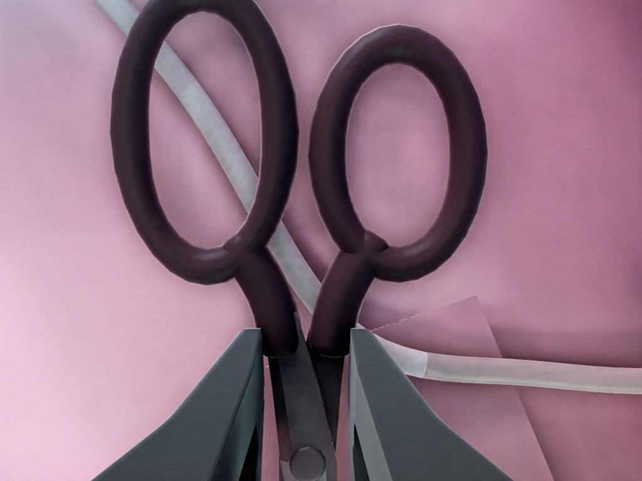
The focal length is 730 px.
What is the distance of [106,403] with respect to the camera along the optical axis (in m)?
0.141

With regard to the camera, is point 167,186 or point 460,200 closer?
point 460,200

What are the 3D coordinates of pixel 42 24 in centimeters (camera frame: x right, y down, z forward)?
(-5.1, -4.0, 13.5)

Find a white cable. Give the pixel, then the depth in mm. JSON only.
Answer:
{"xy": [602, 376], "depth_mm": 135}

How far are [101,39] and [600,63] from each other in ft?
0.305

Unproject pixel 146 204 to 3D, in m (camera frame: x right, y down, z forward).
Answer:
(-0.026, -0.005, 0.110)

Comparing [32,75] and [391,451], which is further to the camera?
[32,75]

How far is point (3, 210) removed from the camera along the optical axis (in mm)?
138

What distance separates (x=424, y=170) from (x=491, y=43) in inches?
1.05

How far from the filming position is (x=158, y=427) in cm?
7.8

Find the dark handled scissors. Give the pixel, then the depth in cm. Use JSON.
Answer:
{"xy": [311, 436], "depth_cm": 11.4}

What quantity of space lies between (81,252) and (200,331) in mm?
27

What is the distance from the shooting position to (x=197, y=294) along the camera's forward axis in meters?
0.139

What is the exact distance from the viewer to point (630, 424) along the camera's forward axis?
14.2 centimetres

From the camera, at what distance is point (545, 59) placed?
0.448ft

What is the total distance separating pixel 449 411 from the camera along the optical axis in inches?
5.42

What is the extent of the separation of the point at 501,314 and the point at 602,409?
0.090 feet

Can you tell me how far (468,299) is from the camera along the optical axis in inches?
5.49
